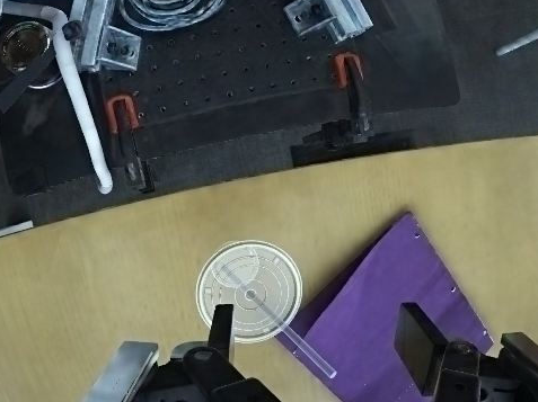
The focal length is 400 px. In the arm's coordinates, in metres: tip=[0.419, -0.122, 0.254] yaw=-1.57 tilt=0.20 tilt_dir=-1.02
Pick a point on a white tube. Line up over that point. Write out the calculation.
White tube: at (65, 34)
Spot straight below the gripper: (248, 241)
Gap right in the picture ~ -0.177 m
Gap up in the picture ~ 0.208 m
Picture right, in the arm's axes = (cos(yaw), sin(yaw)) = (cos(-1.57), sin(-1.57)) = (0.001, -1.000)
Picture up, in the arm's axes = (-sin(yaw), cos(yaw)) = (1.000, 0.001)
Move = gap right * picture right + gap up * picture up = -0.177 * (0.001, -1.000) + 0.208 * (1.000, 0.001) = (0.208, 0.177) m
Goal = tip + move = (0.419, -0.122) + (0.208, 0.177) = (0.627, 0.055) m
Distance to move = sqrt(0.208**2 + 0.177**2) = 0.273 m
Lined up to begin with (within 0.02 m)? 0.273 >= 0.02, so no
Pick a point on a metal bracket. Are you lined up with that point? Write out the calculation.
Metal bracket: at (318, 17)
Spot straight below the gripper: (248, 241)
Gap right in the picture ~ 0.097 m
Gap up in the picture ~ 0.252 m
Picture right, in the arm's axes = (cos(yaw), sin(yaw)) = (cos(-1.57), sin(-1.57)) = (0.001, -1.000)
Picture up, in the arm's axes = (-sin(yaw), cos(yaw)) = (1.000, 0.001)
Move = gap right * picture right + gap up * picture up = 0.097 * (0.001, -1.000) + 0.252 * (1.000, 0.001) = (0.252, -0.097) m
Goal = tip + move = (0.419, -0.122) + (0.252, -0.097) = (0.671, -0.219) m
Distance to move = sqrt(0.252**2 + (-0.097)**2) = 0.270 m
Lined up (within 0.02 m)? 0.270 >= 0.02, so no
